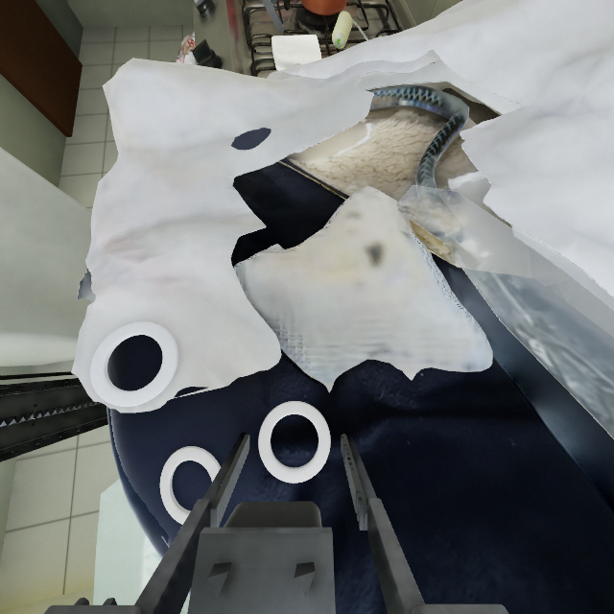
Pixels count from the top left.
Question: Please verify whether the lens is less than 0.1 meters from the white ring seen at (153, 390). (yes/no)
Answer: No

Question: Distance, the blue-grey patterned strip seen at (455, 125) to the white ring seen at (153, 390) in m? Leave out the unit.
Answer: 0.342

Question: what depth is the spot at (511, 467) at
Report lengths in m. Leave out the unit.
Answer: 0.153

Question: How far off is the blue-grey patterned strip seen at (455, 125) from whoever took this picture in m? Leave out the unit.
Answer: 0.191

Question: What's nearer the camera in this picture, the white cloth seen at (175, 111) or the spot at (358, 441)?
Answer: spot at (358, 441)

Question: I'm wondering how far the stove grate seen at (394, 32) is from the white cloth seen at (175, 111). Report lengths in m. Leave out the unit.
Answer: 0.765

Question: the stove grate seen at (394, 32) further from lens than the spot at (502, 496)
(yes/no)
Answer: Yes

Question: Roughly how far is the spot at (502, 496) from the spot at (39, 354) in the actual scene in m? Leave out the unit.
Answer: 1.517

